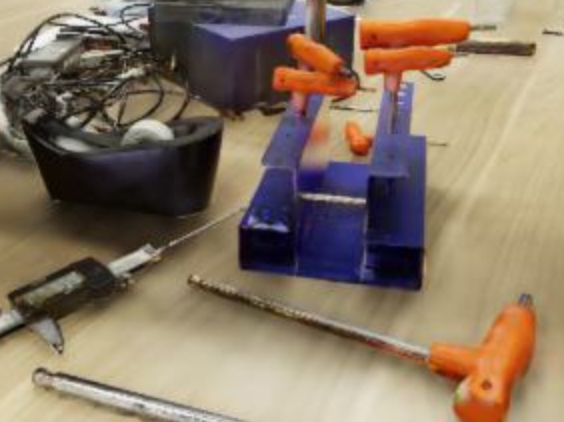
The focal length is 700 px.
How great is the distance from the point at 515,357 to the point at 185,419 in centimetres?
17.8

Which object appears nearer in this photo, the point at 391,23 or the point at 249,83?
the point at 391,23

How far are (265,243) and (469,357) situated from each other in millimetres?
185

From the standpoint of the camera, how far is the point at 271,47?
735 millimetres

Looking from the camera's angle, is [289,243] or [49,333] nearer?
[49,333]

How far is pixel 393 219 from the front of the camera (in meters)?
0.481

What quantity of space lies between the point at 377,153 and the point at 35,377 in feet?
0.814

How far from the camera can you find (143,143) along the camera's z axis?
1.746ft

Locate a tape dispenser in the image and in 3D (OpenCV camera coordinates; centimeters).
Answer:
(147, 127), at (-10.5, -6.5, 53.9)

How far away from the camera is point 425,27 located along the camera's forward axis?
0.467 meters

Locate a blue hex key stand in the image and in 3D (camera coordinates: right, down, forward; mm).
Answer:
[319,235], at (28, 18, 526)

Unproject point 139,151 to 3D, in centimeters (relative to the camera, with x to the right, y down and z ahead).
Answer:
(-10.7, -4.5, 52.0)

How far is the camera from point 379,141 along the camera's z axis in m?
0.478

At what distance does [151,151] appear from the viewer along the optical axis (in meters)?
0.518

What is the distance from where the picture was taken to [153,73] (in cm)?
81.2

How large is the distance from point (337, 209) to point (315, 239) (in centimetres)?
5.0

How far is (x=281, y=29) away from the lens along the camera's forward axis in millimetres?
735

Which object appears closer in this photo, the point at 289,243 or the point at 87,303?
the point at 87,303

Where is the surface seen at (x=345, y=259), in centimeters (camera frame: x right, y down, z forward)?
(4.5, 3.4, 49.7)
